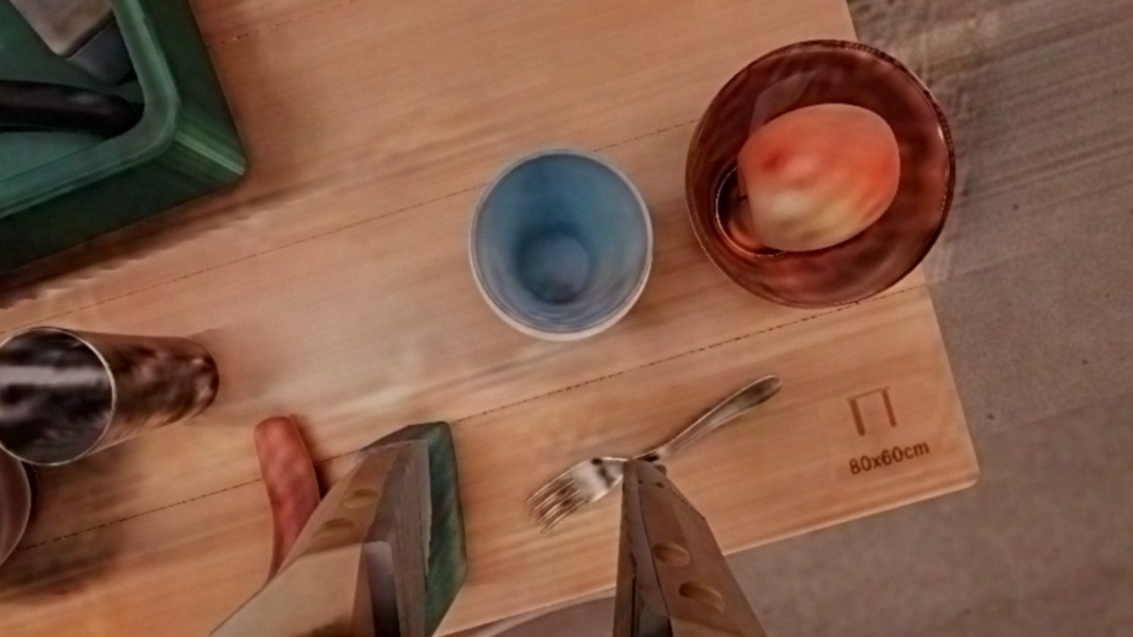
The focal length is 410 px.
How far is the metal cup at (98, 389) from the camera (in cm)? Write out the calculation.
Actual size ≈ 6.3 cm
Opposite edges: (98, 332), (98, 450)
Size in the image = 450 - 332 = 118 px
Depth = focal length × actual size / size in the image = 410 × 6.3 / 118 = 21.9 cm
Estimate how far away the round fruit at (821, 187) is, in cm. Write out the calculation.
Actual size ≈ 7.5 cm
Opposite edges: (795, 109), (840, 242)
Size in the image = √((840 - 795)² + (242 - 109)²) = 140 px
Depth = focal length × actual size / size in the image = 410 × 7.5 / 140 = 22.0 cm
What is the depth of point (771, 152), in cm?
21.6
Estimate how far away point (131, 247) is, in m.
0.290
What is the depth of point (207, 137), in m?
0.248
